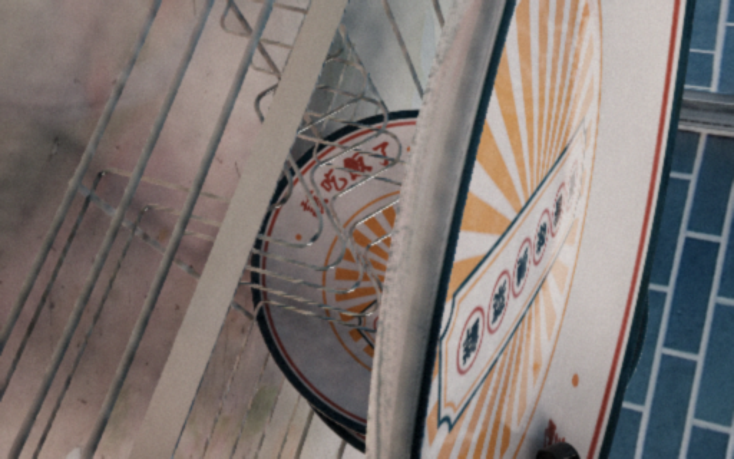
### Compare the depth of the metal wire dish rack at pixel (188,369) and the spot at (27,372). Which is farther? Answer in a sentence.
The farther one is the spot at (27,372).

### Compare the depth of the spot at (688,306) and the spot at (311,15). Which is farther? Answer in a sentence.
The farther one is the spot at (688,306).

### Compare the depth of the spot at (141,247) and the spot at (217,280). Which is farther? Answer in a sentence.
The farther one is the spot at (141,247).

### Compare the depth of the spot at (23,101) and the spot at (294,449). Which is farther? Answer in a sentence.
The farther one is the spot at (294,449).

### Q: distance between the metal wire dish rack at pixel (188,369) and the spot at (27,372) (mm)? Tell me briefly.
Best guess: 129mm.

